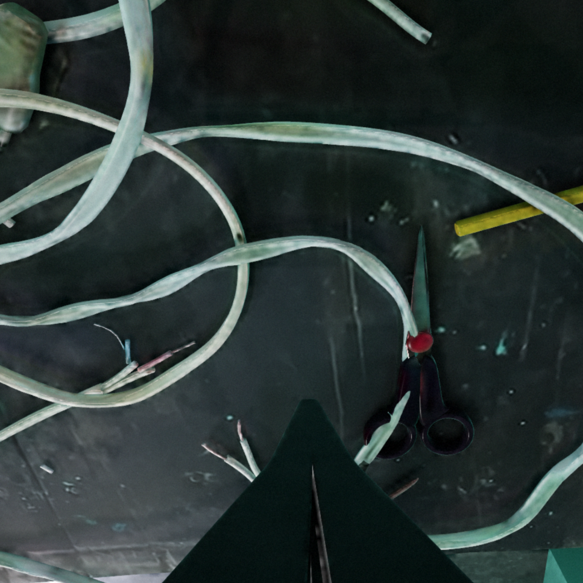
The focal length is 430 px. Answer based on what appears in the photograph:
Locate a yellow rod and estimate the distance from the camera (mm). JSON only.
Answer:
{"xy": [483, 222], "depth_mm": 178}

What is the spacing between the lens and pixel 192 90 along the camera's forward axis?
16.4cm

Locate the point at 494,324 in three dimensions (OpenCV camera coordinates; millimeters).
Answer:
(98, 16, 209)

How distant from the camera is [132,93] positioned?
12.9 cm

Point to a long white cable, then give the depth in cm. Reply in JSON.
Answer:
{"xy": [258, 248], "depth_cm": 18.0}

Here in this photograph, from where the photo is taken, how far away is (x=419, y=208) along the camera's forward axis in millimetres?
183

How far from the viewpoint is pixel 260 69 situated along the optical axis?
160mm

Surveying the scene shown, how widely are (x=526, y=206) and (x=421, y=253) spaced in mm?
45

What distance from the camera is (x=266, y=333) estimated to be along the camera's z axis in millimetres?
213

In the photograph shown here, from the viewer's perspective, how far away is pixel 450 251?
0.192 meters

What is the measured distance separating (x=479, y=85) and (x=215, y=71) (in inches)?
3.87

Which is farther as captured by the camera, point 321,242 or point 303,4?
point 321,242

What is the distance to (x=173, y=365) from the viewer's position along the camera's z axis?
22.4 centimetres

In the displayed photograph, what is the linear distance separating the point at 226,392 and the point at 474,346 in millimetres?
129

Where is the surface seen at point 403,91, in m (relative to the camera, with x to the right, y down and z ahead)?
(0.042, -0.075, 0.163)

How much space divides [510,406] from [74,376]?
0.761ft

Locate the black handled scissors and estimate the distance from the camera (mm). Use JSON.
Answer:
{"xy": [426, 377], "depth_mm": 213}

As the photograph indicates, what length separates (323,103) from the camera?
16.5cm

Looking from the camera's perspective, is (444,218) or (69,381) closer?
(444,218)

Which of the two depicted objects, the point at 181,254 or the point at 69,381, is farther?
the point at 69,381
